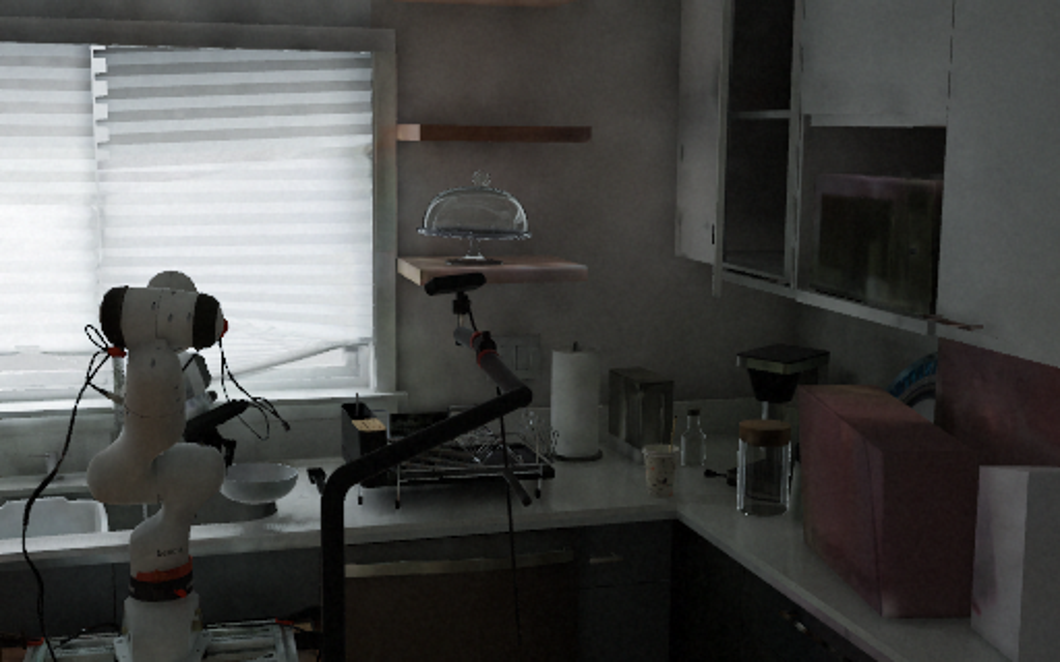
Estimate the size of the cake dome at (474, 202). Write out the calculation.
True span ≈ 22.9 cm
Edge pixels: (429, 202), (521, 202)
Span in the image = 521 - 429 = 92 px
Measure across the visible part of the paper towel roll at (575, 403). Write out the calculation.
True span ≈ 28.2 cm
Edge pixels: (575, 351), (575, 457)
Span in the image = 457 - 351 = 106 px
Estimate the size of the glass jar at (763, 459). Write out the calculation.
True span ≈ 21.9 cm
Edge pixels: (761, 516), (765, 420)
Span in the image = sqrt((765 - 761)^2 + (516 - 420)^2) = 96 px
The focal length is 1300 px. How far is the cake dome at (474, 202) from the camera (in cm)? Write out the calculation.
Distance = focal length * true span / span in the image = 1300 * 22.9 / 92 = 323.6 cm
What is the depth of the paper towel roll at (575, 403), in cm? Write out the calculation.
Distance = focal length * true span / span in the image = 1300 * 28.2 / 106 = 345.8 cm
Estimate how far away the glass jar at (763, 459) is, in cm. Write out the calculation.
Distance = focal length * true span / span in the image = 1300 * 21.9 / 96 = 296.6 cm
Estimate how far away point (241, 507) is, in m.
3.269
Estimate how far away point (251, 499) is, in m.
2.838
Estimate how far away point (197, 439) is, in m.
2.805
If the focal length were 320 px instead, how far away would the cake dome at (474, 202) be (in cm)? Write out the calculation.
Distance = focal length * true span / span in the image = 320 * 22.9 / 92 = 79.7 cm
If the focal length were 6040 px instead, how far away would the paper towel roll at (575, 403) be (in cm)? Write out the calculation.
Distance = focal length * true span / span in the image = 6040 * 28.2 / 106 = 1606.9 cm
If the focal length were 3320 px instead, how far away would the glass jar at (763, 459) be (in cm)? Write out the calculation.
Distance = focal length * true span / span in the image = 3320 * 21.9 / 96 = 757.4 cm
